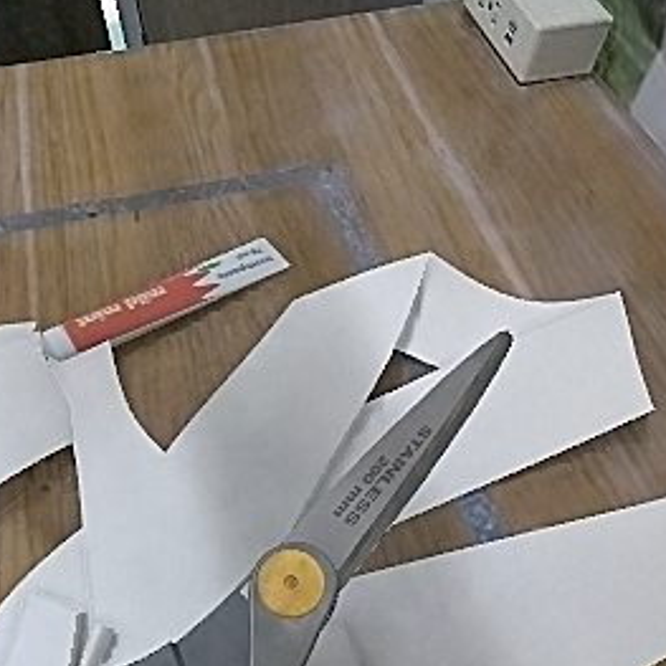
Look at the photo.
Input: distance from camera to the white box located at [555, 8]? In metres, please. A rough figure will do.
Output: Approx. 0.59 metres
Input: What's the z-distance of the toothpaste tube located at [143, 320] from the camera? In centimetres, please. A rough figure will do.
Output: Approx. 39 centimetres
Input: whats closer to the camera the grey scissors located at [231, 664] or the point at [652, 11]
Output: The grey scissors located at [231, 664]
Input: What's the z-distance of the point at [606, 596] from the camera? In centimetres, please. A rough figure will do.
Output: Approx. 30 centimetres
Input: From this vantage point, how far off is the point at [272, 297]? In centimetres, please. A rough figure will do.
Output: Approx. 43 centimetres
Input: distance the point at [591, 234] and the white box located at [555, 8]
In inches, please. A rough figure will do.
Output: Approx. 9 inches
